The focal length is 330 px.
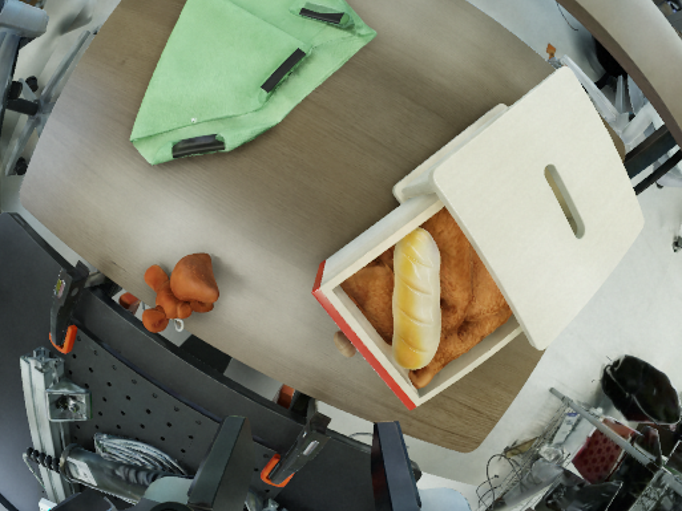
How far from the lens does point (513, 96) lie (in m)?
0.278

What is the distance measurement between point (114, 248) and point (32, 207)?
138 mm

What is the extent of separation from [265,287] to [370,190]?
0.410 ft

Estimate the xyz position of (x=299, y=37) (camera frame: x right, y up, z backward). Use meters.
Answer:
(-0.037, 0.200, -0.250)

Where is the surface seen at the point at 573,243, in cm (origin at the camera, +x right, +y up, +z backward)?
(15.8, 0.7, -18.2)

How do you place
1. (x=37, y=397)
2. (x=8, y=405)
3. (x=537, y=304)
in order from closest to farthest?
(x=537, y=304), (x=37, y=397), (x=8, y=405)

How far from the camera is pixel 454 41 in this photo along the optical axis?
0.875 feet

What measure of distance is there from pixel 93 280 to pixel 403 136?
0.332m

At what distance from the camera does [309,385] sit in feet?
0.966

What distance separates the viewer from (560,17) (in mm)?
938

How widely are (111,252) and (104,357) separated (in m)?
0.107

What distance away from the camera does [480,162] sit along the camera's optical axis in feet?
0.561

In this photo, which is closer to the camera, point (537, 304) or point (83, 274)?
point (537, 304)

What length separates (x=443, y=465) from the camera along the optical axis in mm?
1152

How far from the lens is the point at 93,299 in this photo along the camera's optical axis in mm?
257

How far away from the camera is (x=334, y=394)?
29.8 cm
